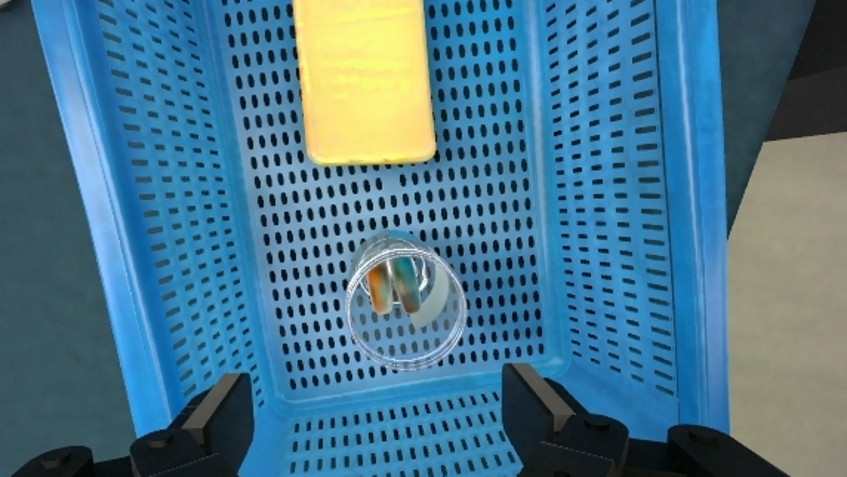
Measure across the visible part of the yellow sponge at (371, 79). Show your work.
Physical span ≈ 7.0 cm
Opposite edges: (300, 86), (429, 75)
Span in pixels = √((429 − 300)² + (86 − 75)²) = 129 px
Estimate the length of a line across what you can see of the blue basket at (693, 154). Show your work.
Physical span ≈ 26.9 cm
Opposite edges: (96, 259), (726, 249)
Span in pixels = √((726 − 96)² + (259 − 249)²) = 630 px
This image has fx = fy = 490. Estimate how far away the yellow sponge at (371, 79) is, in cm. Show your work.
Depth = focal length × physical span ÷ span in pixels = 490 × 7.0 ÷ 129 = 26.6 cm
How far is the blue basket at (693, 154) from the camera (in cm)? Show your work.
Depth = focal length × physical span ÷ span in pixels = 490 × 26.9 ÷ 630 = 20.9 cm
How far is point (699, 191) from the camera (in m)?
0.206
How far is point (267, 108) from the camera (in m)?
0.290
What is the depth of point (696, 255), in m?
0.210
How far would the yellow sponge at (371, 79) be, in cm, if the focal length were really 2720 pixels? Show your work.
Depth = focal length × physical span ÷ span in pixels = 2720 × 7.0 ÷ 129 = 147.6 cm
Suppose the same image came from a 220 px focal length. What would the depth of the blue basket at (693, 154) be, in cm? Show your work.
Depth = focal length × physical span ÷ span in pixels = 220 × 26.9 ÷ 630 = 9.4 cm
